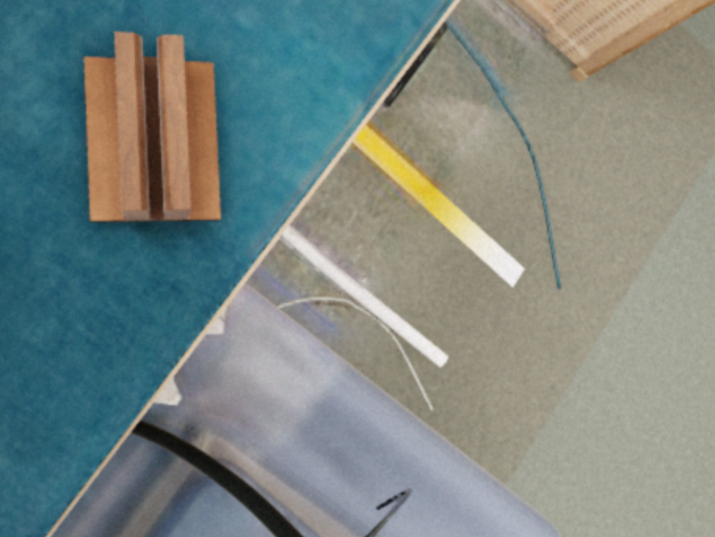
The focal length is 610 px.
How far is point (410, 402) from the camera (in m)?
1.158
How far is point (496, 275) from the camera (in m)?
1.214
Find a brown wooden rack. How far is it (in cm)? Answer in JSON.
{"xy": [129, 178], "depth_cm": 30.4}
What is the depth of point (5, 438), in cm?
31.8
